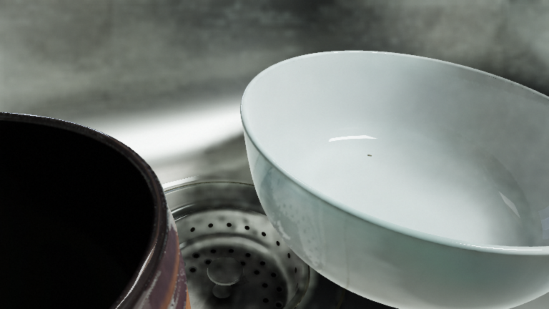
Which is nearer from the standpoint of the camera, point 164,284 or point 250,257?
point 164,284

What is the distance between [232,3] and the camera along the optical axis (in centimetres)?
26.6

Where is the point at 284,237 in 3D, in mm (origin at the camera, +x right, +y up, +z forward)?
(4, -36, 188)

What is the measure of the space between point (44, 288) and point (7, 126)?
2.31 inches

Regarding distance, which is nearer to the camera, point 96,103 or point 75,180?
point 75,180

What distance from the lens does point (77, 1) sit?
22.1 cm

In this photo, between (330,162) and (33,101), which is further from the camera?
(330,162)

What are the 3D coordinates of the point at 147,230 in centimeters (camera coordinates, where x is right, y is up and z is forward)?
(-3.0, -1.8, 10.2)

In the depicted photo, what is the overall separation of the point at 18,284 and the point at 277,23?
0.22m

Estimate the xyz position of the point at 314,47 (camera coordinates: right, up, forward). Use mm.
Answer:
(29, 77, 315)

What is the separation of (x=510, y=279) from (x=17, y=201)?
0.501ft

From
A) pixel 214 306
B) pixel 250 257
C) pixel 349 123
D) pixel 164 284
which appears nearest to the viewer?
pixel 164 284

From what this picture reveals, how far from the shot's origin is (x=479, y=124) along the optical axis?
27.3cm

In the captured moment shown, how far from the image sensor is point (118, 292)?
0.13m

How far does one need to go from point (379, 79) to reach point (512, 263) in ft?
0.55

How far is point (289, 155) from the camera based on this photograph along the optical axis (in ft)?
0.86

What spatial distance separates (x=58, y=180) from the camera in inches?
4.37

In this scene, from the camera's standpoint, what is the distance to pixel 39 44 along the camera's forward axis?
22.1 centimetres

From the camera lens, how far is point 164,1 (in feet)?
0.80

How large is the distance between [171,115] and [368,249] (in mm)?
167

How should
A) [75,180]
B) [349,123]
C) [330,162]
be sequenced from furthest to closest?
1. [349,123]
2. [330,162]
3. [75,180]

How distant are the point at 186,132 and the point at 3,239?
160 mm

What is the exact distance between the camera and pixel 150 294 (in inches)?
2.53
